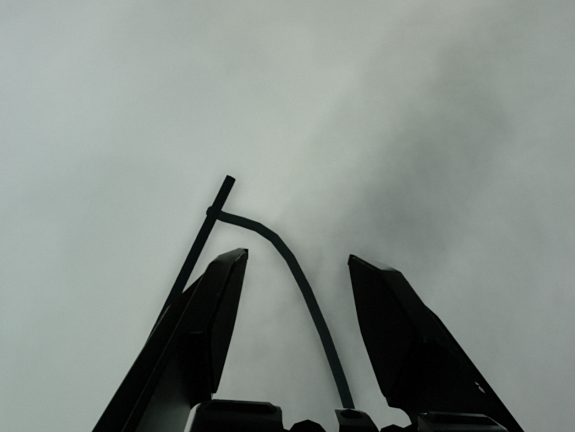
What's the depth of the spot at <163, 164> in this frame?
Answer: 5.2 inches.
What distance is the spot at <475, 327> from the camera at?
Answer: 4.9 inches.
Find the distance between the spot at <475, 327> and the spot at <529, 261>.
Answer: 2.0 inches.
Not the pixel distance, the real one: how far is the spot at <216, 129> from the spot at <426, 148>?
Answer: 5.1 inches.
